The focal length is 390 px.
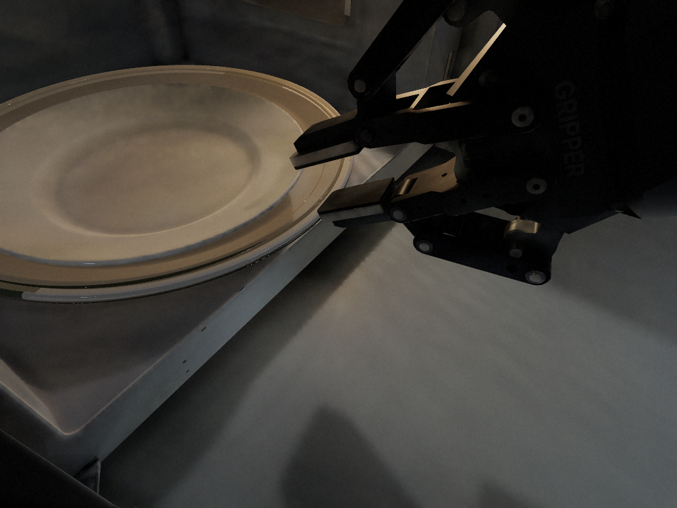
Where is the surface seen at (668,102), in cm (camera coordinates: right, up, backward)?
(8.1, 3.7, -9.6)

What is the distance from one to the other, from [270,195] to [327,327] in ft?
0.274

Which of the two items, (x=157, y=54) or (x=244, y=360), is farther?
(x=157, y=54)

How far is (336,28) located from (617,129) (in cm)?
23.1

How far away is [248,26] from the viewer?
337mm

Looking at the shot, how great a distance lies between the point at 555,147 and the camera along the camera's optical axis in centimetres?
13.2

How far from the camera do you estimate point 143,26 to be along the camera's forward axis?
36.6 cm

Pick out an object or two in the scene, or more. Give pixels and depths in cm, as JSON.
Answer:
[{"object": "plate", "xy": [81, 172], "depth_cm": 24.2}]

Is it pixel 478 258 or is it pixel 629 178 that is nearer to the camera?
pixel 629 178

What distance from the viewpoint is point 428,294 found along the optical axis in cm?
25.2

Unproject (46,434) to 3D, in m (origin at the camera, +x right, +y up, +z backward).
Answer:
(-0.099, -0.061, -0.132)

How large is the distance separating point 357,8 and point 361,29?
1.4 cm

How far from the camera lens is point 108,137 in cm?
27.0

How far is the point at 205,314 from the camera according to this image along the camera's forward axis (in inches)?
7.24

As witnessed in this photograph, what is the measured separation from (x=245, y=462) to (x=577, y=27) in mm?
205

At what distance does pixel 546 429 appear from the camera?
19.5 centimetres

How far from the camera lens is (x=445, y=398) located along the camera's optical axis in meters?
0.204

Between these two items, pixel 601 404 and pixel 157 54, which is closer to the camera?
pixel 601 404
